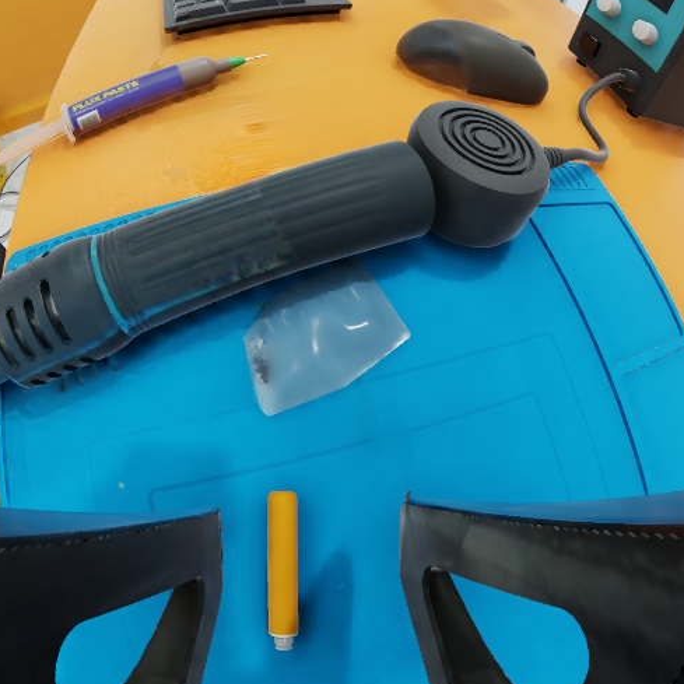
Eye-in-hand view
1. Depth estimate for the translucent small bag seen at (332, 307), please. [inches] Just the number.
5.0
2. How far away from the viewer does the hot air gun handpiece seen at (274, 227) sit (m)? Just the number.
0.106
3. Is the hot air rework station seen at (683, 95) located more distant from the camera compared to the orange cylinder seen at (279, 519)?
Yes
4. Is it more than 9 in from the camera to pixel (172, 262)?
No
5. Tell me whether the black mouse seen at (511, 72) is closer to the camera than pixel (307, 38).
Yes
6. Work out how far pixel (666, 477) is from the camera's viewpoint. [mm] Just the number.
121
